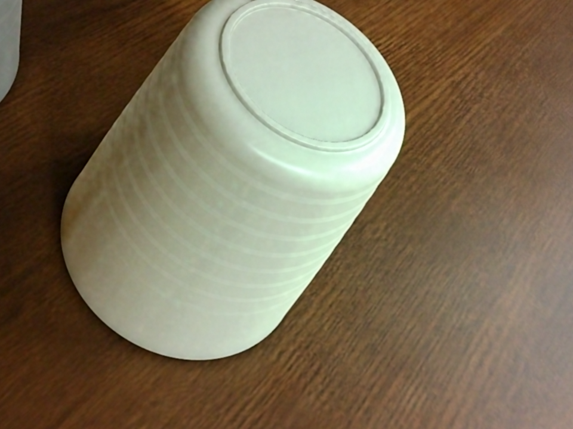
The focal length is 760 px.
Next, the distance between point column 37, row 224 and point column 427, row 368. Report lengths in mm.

~132 mm.

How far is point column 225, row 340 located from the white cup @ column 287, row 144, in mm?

~74 mm.

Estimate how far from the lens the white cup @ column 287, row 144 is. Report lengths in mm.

~156 mm.

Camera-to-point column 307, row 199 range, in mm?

~161 mm.

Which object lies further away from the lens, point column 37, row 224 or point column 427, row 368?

Point column 427, row 368.

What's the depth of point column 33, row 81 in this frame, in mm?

~238 mm.

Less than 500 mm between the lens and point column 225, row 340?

Yes.

